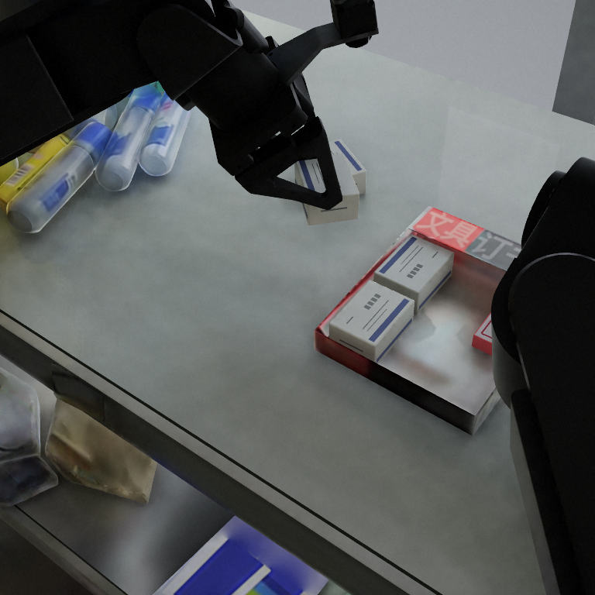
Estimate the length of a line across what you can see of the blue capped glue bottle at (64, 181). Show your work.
True span ≈ 3.4 cm
Endpoints: (47, 163), (75, 192)
Apparent span = √((75 - 47)² + (192 - 163)²) = 40 px
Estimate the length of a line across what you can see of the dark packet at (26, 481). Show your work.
True span ≈ 5.0 cm
Endpoints: (21, 458), (30, 497)
Apparent span = √((30 - 21)² + (497 - 458)²) = 40 px
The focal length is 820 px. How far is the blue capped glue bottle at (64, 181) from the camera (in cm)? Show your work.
Distance = focal length · true span / apparent span = 820 · 3.4 / 40 = 69.7 cm
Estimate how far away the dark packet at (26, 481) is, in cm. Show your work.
Distance = focal length · true span / apparent span = 820 · 5.0 / 40 = 102.5 cm
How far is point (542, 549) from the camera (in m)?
0.30
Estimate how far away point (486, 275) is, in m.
0.64
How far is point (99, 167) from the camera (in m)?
0.72
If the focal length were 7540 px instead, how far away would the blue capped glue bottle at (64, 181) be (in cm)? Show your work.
Distance = focal length · true span / apparent span = 7540 · 3.4 / 40 = 640.9 cm
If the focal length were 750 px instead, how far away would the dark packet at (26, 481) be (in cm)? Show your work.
Distance = focal length · true span / apparent span = 750 · 5.0 / 40 = 93.8 cm
